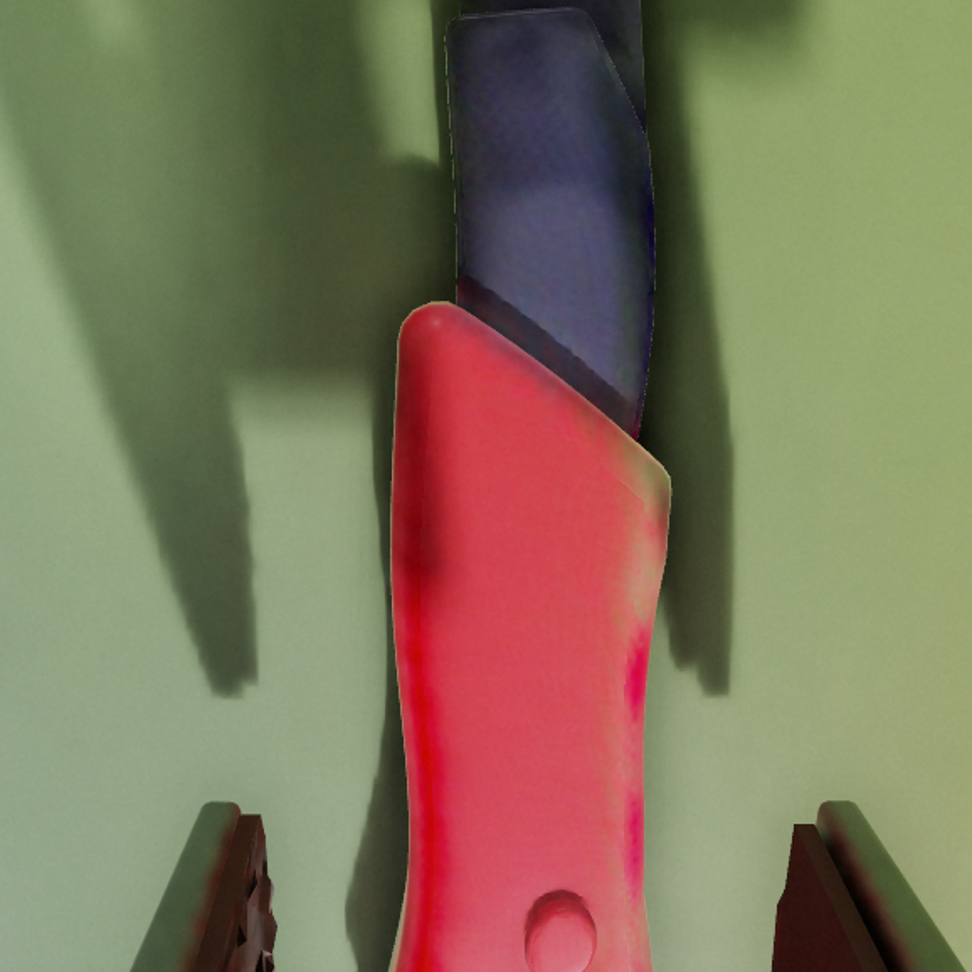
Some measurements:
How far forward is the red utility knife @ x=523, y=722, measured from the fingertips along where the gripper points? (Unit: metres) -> 0.011 m
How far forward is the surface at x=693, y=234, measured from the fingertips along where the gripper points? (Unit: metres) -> 0.037 m
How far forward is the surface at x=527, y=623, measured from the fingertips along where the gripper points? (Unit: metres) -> 0.013 m
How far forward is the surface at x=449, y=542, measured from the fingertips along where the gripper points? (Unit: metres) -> 0.015 m
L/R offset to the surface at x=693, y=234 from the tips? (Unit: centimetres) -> 2.1 cm to the right
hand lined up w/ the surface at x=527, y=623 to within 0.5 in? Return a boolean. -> False
